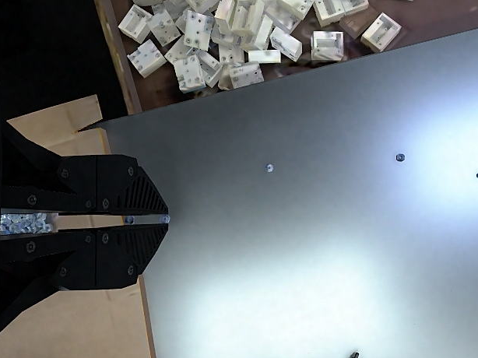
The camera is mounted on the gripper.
How wide is the white block at (147, 57), for grasping purposes?
Answer:
Roughly 0.034 m.
